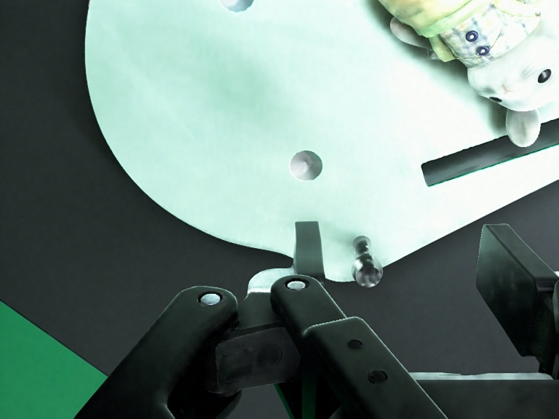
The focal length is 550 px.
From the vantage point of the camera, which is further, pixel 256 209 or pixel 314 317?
pixel 256 209

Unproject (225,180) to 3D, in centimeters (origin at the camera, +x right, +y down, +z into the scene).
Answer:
(-2.2, -1.2, 22.6)

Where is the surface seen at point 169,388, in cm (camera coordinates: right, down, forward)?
(-1.9, 3.1, 9.4)

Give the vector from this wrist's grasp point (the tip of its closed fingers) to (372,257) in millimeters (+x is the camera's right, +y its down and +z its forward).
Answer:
(0, 7, 44)

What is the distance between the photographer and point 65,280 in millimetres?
278

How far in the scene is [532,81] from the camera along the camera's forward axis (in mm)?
172

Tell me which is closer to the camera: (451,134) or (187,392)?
(187,392)

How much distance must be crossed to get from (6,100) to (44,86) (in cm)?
1.9

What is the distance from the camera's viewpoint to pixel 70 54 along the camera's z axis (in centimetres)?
22.6

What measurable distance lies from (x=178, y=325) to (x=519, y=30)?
13.5 cm

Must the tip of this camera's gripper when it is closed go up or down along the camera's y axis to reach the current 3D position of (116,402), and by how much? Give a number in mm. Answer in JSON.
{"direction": "down", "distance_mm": 19}

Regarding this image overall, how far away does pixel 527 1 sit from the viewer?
16.2 cm

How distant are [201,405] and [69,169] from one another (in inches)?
6.36

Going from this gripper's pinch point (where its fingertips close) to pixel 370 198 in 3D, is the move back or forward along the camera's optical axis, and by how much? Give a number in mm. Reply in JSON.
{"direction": "forward", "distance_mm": 55}

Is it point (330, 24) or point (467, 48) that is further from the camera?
point (330, 24)

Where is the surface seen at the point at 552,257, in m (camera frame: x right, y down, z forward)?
(0.130, 0.023, 0.263)

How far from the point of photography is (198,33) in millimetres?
199

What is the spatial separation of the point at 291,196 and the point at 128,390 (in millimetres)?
144

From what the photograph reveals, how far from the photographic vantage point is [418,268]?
26.9cm

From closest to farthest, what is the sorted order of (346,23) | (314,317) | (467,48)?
(314,317), (467,48), (346,23)

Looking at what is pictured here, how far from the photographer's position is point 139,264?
272mm

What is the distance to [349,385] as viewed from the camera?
8.8 centimetres

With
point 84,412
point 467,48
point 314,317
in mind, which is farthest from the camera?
point 467,48

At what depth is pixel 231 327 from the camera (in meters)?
0.12

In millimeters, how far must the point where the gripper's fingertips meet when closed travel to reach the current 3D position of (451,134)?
65

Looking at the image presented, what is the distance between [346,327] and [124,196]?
0.18 m

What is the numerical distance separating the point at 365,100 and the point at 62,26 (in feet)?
0.40
